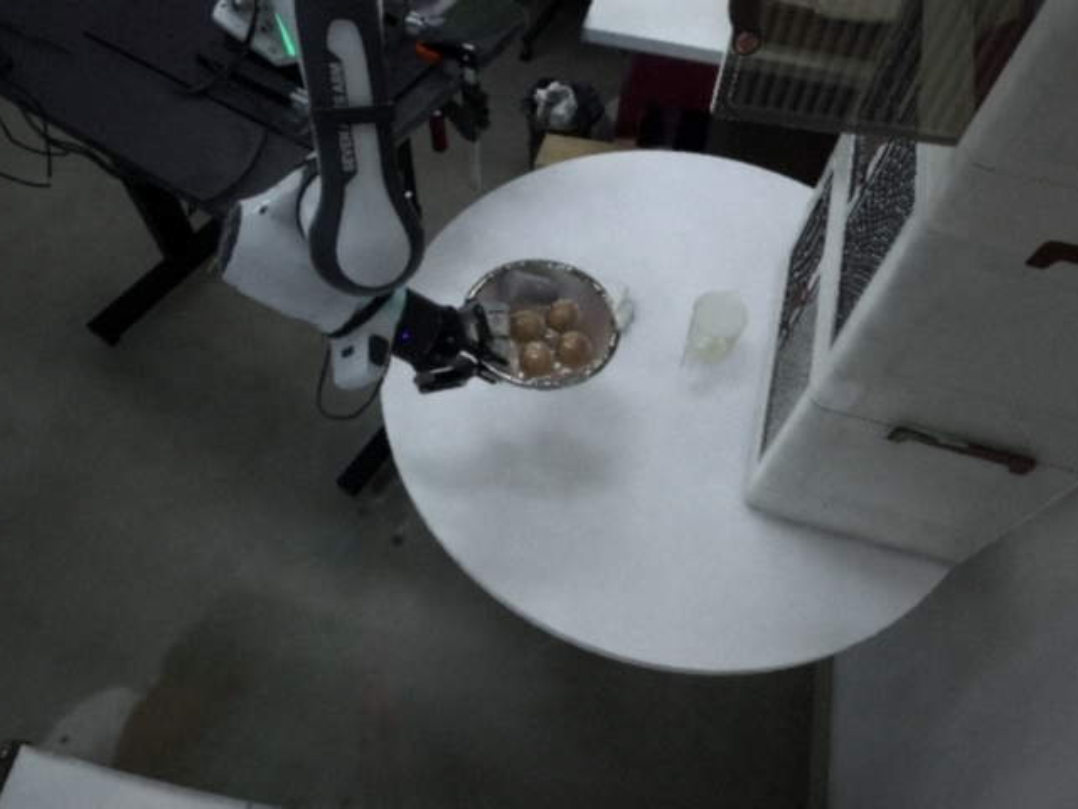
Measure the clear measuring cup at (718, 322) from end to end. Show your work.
Actual span: about 10.8 cm
Edge pixels: (709, 363), (725, 291)
Span in the image = sqrt((725 - 709)^2 + (363 - 291)^2) = 74 px
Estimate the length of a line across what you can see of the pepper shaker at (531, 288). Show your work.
Actual span: about 7.4 cm
Edge pixels: (502, 286), (558, 290)
Span in the image = sqrt((558 - 502)^2 + (290 - 286)^2) = 56 px
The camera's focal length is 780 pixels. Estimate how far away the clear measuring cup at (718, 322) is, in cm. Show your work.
Distance from the camera = focal length * actual span / span in the image = 780 * 10.8 / 74 = 113.8 cm
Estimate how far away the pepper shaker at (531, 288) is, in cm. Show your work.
Distance from the camera = focal length * actual span / span in the image = 780 * 7.4 / 56 = 103.1 cm
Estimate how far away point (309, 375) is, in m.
2.003
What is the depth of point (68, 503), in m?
1.792
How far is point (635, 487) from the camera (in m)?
1.064
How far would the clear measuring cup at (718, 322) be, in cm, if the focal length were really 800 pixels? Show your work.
Distance from the camera = focal length * actual span / span in the image = 800 * 10.8 / 74 = 116.8 cm
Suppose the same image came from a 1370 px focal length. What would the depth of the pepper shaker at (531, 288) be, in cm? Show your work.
Distance from the camera = focal length * actual span / span in the image = 1370 * 7.4 / 56 = 181.0 cm
